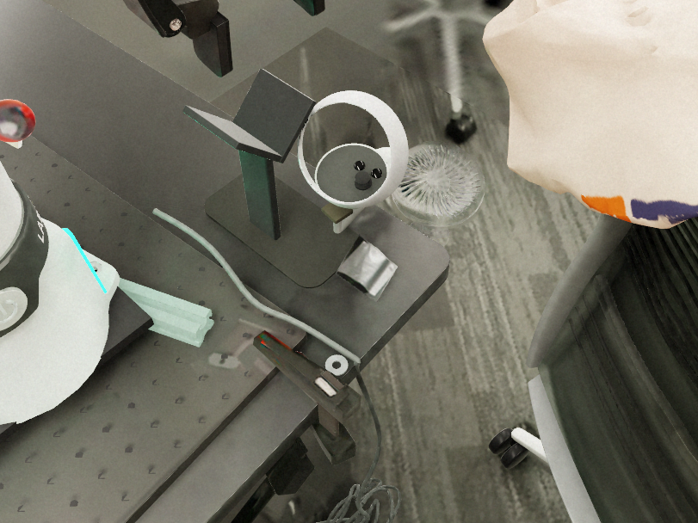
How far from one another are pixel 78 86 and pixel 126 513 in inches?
20.35

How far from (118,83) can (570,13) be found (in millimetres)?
628

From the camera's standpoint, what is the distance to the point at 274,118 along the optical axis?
1.987 ft

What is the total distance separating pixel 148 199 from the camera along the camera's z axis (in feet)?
2.414

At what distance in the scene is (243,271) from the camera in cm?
68.0

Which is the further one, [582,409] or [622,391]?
[582,409]

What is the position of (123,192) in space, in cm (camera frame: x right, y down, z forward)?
(-22.7, -7.0, 74.3)

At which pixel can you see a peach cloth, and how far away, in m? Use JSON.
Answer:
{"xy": [596, 51], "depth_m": 0.346}

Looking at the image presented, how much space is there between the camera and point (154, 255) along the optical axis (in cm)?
67.1

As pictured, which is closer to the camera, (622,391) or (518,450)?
(622,391)

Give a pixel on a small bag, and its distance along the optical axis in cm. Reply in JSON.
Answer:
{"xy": [359, 267], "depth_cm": 67.7}

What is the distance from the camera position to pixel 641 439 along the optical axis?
0.747 m

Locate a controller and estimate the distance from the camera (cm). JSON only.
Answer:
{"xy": [384, 172], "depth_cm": 64.7}

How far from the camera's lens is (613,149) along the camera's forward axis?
35.8cm

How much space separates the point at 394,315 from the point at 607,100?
1.079 ft

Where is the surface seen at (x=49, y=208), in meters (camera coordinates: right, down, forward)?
(-0.287, -0.051, 0.707)

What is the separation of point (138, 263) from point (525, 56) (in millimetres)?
418

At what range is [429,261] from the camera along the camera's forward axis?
2.243ft

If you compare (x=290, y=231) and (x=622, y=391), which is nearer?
(x=290, y=231)

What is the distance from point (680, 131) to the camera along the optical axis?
32.6 centimetres
